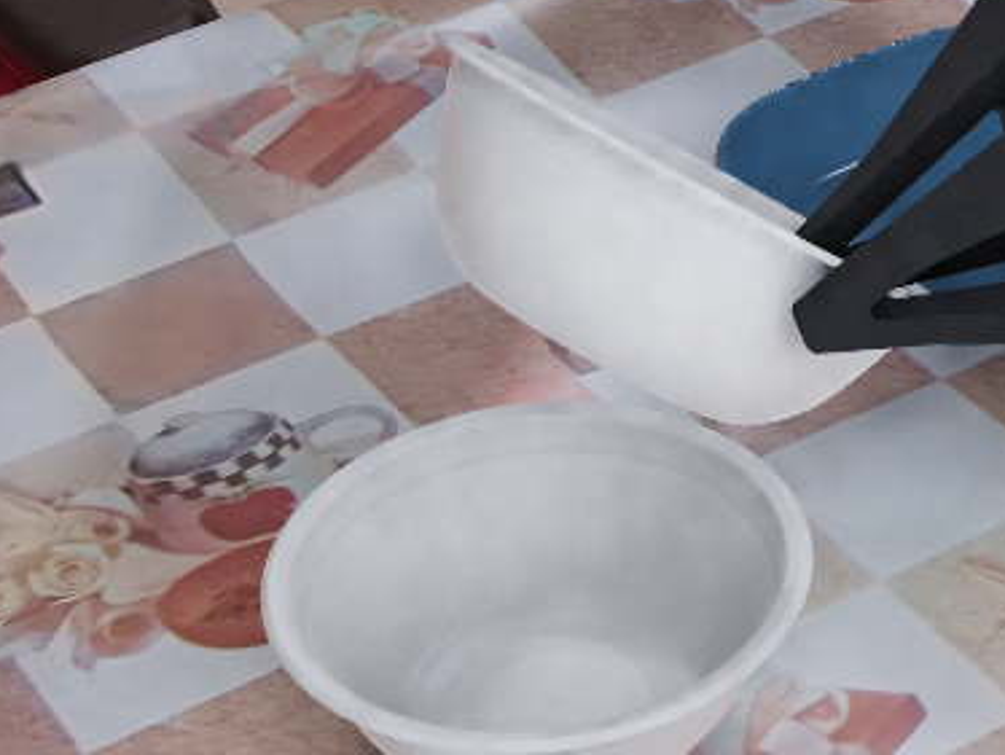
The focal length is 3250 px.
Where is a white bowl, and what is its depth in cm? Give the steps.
Position in the image: (533, 221)
Edges: (438, 146), (856, 376)
Size in pixels = √((856 - 438)² + (376 - 146)²) = 477 px
Real size ≈ 10.5 cm
Distance = focal length × real size / size in pixels = 3250 × 10.5 / 477 = 71.5 cm
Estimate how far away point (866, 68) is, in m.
1.033
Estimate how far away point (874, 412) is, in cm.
92.2
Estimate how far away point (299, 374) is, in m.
0.955
